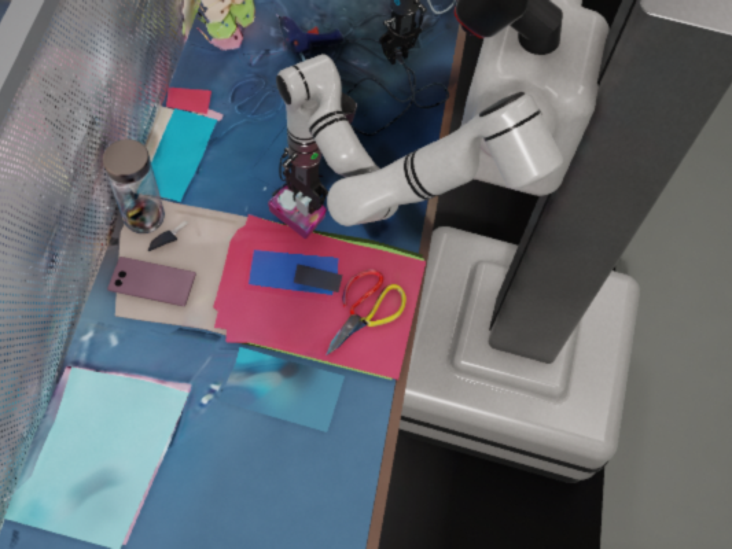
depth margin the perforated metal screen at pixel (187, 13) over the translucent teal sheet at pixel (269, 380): 0.33 m
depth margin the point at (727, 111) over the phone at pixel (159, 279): 1.25 m
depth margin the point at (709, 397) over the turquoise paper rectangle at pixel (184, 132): 0.61 m
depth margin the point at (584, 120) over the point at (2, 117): 0.17 m
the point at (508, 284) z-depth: 1.88 m
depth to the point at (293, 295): 1.66 m
